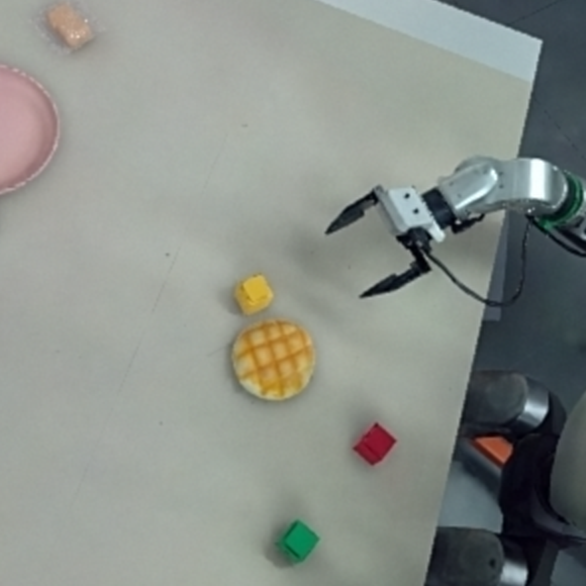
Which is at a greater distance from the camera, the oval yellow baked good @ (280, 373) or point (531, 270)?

Point (531, 270).

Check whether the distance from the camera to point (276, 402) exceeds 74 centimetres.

Yes.

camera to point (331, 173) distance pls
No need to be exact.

110 centimetres.

